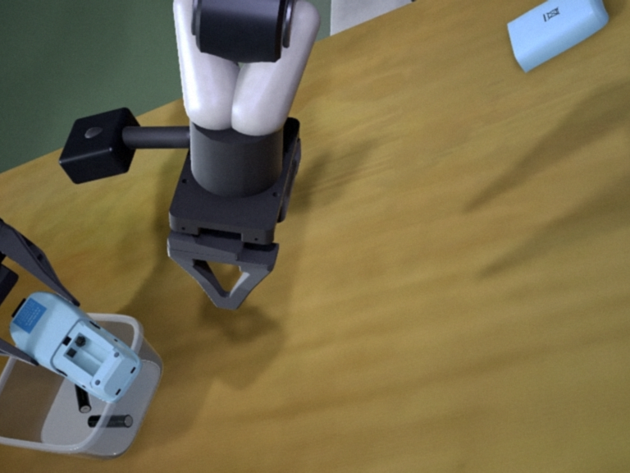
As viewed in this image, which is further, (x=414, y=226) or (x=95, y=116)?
(x=414, y=226)

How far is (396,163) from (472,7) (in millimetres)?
149

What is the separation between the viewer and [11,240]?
3.495 ft

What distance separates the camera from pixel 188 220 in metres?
0.827

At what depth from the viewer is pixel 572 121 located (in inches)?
38.09

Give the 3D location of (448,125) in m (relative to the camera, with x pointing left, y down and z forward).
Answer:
(-0.102, -0.085, 1.043)

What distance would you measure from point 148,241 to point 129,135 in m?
0.354

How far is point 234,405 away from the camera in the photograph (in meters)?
1.019

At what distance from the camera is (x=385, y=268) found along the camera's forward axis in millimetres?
1001

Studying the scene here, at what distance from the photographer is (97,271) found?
3.995 ft

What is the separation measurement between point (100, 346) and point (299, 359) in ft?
0.483

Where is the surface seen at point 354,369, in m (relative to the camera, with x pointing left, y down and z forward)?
(-0.028, 0.094, 0.965)

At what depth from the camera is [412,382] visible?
0.927 meters

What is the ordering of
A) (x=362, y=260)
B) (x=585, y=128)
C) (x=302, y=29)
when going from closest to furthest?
(x=302, y=29)
(x=585, y=128)
(x=362, y=260)

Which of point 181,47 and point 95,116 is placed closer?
point 181,47

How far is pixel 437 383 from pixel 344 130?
11.05 inches

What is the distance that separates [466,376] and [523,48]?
263 mm

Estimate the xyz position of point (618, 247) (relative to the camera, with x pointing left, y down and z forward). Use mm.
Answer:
(-196, 7, 883)

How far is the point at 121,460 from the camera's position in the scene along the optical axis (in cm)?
106.2

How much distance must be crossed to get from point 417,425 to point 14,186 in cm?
63.1

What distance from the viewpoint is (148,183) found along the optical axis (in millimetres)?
1244

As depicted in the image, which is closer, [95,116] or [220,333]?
[95,116]

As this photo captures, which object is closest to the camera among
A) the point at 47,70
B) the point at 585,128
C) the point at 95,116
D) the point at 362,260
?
the point at 95,116
